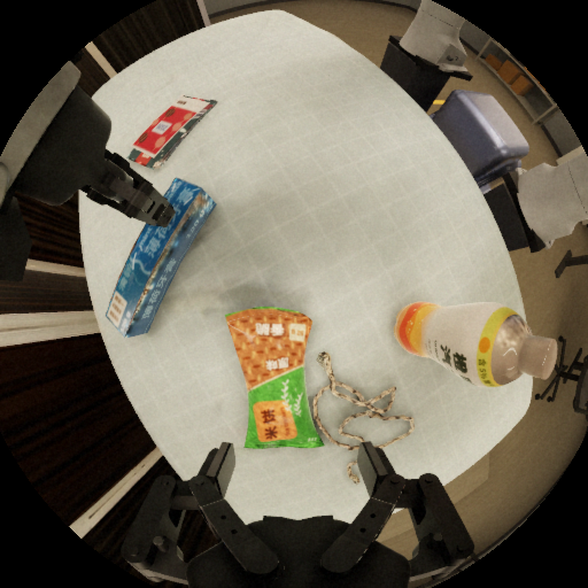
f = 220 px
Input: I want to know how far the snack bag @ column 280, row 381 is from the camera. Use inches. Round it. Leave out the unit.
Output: 9
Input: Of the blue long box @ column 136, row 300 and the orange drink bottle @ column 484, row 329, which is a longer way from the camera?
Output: blue long box
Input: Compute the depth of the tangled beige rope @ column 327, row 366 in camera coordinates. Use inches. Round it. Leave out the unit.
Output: 10
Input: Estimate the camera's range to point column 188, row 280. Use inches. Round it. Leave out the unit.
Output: 11
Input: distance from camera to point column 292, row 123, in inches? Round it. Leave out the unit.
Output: 11
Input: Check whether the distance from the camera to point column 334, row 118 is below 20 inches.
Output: Yes
